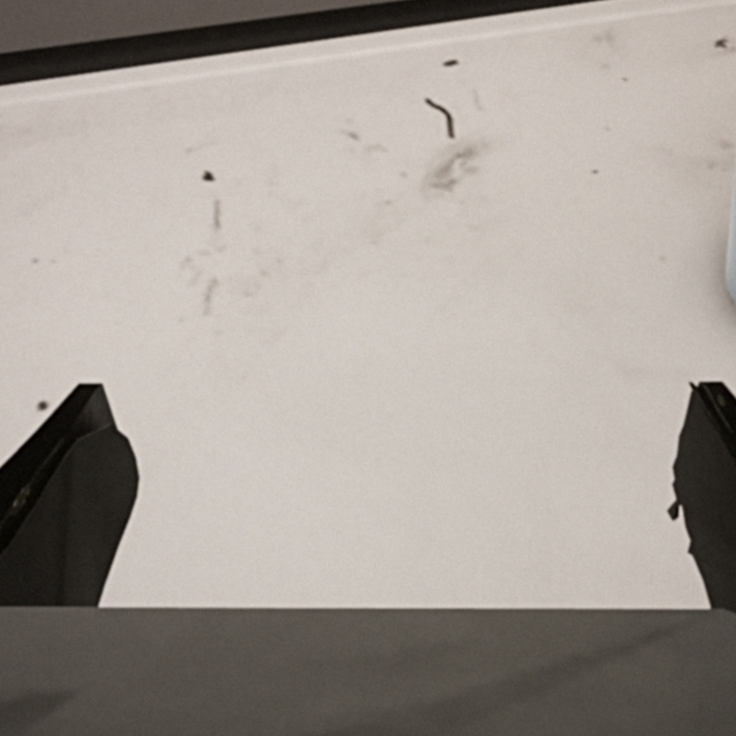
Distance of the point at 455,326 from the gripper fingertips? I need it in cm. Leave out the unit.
20.6

